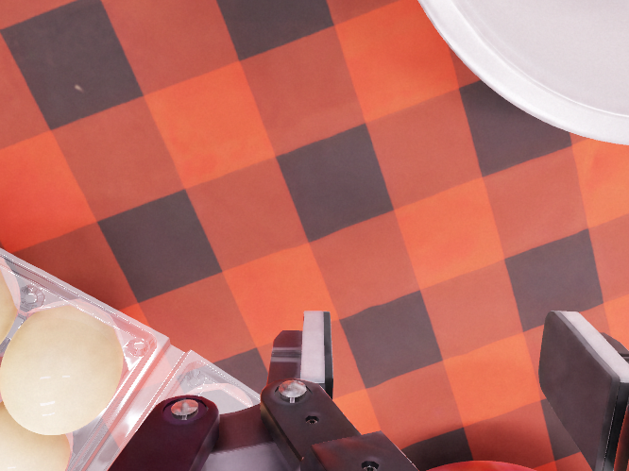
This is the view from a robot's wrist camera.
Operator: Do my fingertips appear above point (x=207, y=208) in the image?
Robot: No.
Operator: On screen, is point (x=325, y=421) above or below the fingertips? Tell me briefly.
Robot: In the frame, point (x=325, y=421) is below the fingertips.
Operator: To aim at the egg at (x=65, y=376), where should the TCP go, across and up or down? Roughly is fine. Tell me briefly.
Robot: 5 inches left and 2 inches down should do it.
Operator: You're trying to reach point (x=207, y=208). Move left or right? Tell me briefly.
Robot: Left, no doubt.
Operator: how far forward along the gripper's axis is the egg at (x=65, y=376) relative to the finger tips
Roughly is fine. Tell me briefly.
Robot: 2 inches along the approach axis.
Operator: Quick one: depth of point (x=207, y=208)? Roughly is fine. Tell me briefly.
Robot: Maybe 11 inches.
